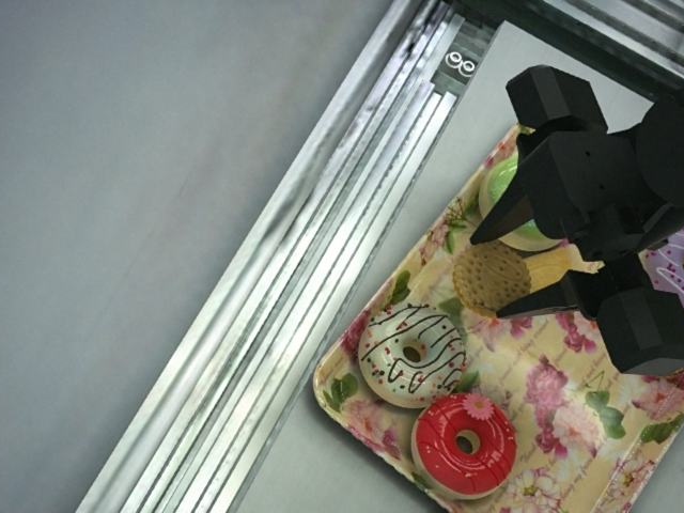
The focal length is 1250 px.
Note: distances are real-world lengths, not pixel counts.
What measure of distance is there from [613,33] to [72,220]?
2.305 ft

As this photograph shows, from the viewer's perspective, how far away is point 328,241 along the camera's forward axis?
89.0 cm

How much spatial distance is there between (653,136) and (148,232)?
24.5 centimetres

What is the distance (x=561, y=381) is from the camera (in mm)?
844

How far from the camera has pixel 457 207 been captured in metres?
0.869

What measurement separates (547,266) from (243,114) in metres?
0.356

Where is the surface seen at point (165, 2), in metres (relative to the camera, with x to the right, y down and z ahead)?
(-0.047, -0.067, 0.332)

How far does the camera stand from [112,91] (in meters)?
0.329

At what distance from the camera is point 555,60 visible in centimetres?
95.4

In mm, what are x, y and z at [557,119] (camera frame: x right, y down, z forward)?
(122, -78, 711)

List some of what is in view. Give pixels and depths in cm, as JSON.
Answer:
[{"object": "red donut", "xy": [475, 475], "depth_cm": 77.3}, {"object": "round brown biscuit", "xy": [487, 291], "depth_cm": 75.7}, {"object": "white donut", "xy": [402, 326], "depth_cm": 80.4}]

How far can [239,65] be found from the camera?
492 mm

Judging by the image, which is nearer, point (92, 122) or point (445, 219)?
point (92, 122)

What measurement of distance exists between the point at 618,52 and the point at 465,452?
1.229 ft

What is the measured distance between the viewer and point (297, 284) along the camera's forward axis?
2.858 ft

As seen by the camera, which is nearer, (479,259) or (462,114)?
(479,259)

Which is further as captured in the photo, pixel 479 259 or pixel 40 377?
pixel 479 259

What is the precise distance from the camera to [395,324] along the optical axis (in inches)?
31.61
